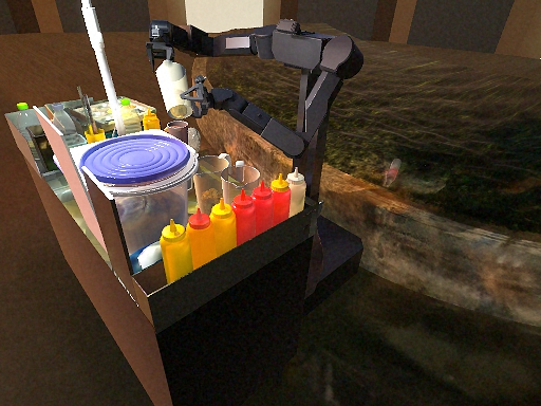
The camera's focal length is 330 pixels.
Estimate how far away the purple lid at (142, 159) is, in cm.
78.7
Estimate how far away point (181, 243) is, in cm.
66.7
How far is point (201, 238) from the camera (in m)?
0.703
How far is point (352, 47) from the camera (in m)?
1.148
